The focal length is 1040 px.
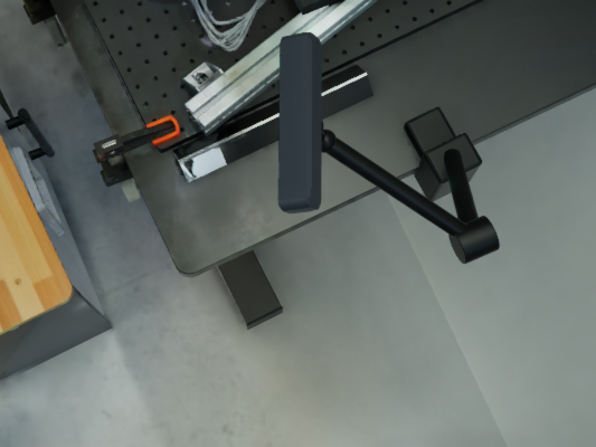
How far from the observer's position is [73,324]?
5.820 ft

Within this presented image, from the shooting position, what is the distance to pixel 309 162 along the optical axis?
0.97 metres

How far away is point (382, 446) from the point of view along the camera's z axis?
1.93m

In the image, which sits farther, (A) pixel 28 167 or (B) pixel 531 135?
(B) pixel 531 135

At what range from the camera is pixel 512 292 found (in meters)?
2.00

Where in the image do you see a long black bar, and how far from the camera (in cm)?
(264, 123), 129.2 cm

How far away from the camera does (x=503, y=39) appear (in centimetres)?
135.0

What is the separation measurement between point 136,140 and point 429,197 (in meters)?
0.38

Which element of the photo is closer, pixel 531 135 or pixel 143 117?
pixel 143 117

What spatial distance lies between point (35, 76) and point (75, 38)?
2.544 feet

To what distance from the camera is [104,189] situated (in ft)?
6.64

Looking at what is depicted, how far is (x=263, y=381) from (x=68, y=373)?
362 millimetres

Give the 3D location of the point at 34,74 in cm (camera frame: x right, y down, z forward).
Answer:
(-52.5, -29.7, 207.4)

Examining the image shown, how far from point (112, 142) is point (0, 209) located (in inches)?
10.18

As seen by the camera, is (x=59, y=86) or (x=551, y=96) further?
(x=59, y=86)

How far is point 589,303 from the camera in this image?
6.552 ft

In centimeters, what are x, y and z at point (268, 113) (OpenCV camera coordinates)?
(-3.6, -13.7, 130.3)

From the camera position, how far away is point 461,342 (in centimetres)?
197.3
